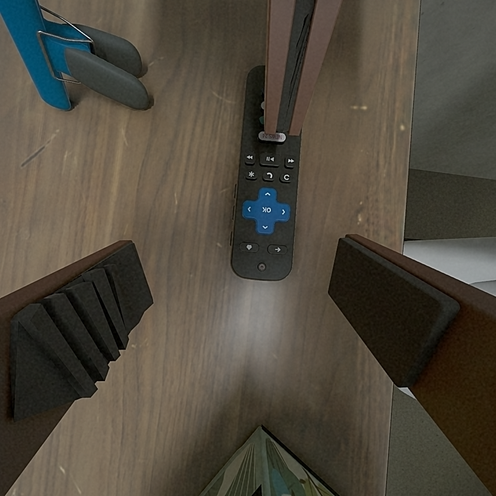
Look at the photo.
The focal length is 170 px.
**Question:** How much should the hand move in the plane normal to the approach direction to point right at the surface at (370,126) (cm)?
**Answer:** right: 9.9 centimeters, up: 6.8 centimeters

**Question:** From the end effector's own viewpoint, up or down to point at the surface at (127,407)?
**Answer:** down

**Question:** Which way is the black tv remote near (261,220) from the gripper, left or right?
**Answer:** right

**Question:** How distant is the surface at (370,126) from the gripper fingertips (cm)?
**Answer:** 15.2 centimeters

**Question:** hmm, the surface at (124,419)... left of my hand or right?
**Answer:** left

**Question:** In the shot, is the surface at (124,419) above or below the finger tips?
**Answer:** below

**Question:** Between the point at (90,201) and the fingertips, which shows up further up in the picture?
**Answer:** the point at (90,201)

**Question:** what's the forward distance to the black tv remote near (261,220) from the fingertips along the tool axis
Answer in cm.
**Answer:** 4.4 centimeters

